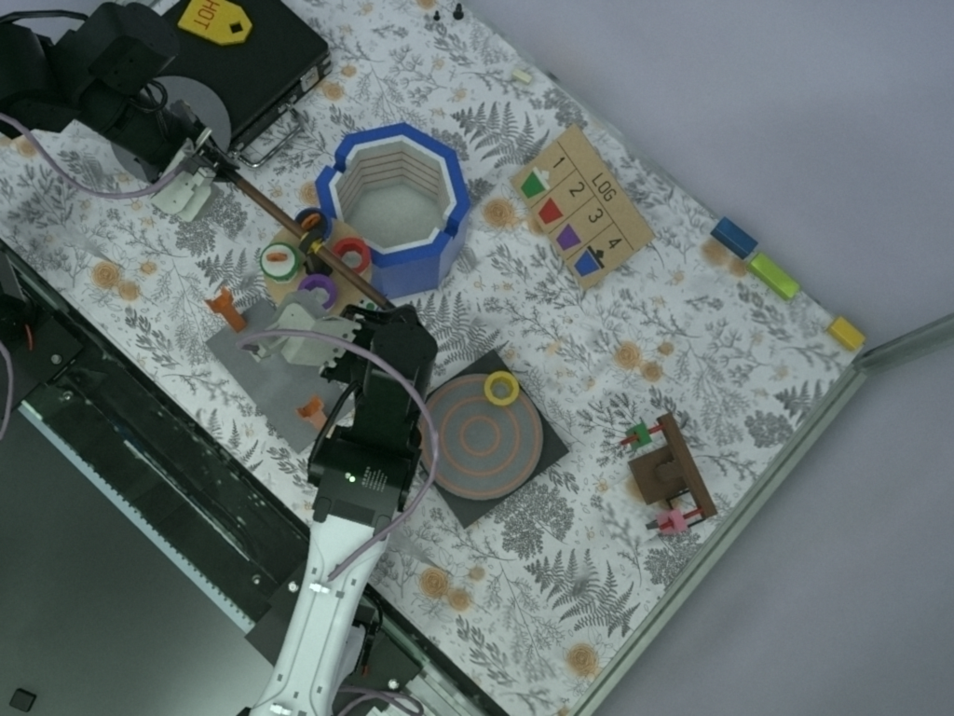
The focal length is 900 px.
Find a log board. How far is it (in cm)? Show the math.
Position in the image: (567, 213)
Opposite edges: (541, 151), (621, 264)
Apparent size = √((621 - 541)² + (264 - 151)²) = 138 px
Actual size ≈ 19.7 cm
Depth = focal length × actual size / apparent size = 900 × 19.7 / 138 = 128.5 cm
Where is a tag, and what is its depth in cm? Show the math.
Position in the image: (221, 14)
Opposite edges: (187, 7), (248, 33)
Apparent size = √((248 - 187)² + (33 - 7)²) = 66 px
Actual size ≈ 9.4 cm
Depth = focal length × actual size / apparent size = 900 × 9.4 / 66 = 128.2 cm
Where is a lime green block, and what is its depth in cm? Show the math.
Position in the image: (775, 282)
Opposite edges: (752, 258), (793, 294)
Apparent size = √((793 - 752)² + (294 - 258)²) = 55 px
Actual size ≈ 7.7 cm
Depth = focal length × actual size / apparent size = 900 × 7.7 / 55 = 126.0 cm
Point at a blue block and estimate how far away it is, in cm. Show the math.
Position in the image: (728, 229)
Opposite edges: (716, 224), (751, 252)
Apparent size = √((751 - 716)² + (252 - 224)²) = 45 px
Actual size ≈ 6.3 cm
Depth = focal length × actual size / apparent size = 900 × 6.3 / 45 = 126.0 cm
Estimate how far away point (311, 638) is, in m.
0.716
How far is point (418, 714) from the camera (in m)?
1.037
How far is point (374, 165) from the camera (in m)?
1.197
